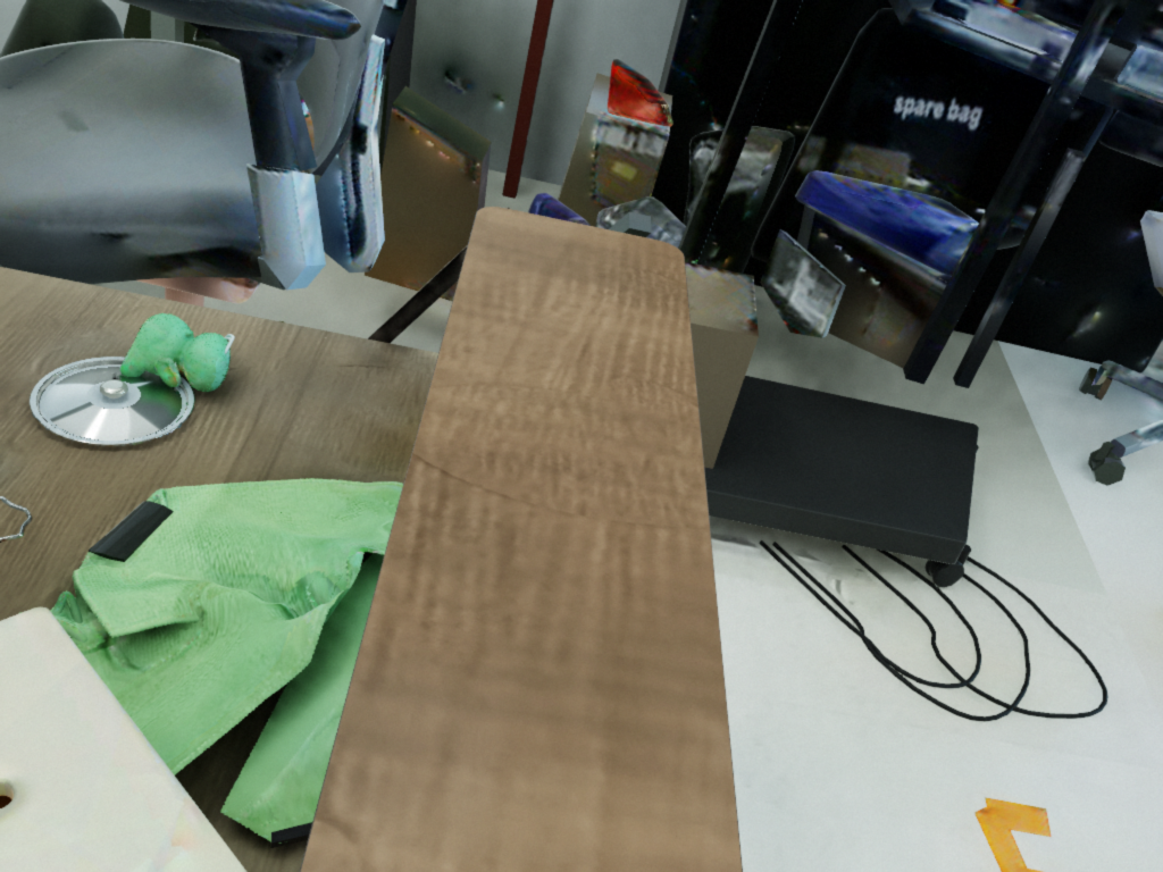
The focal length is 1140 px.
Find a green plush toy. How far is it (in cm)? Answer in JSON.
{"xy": [161, 337], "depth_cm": 74.0}
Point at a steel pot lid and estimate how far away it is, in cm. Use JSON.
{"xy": [78, 407], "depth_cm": 70.7}
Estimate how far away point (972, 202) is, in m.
2.047
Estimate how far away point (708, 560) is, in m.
0.522
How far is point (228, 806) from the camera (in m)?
0.499
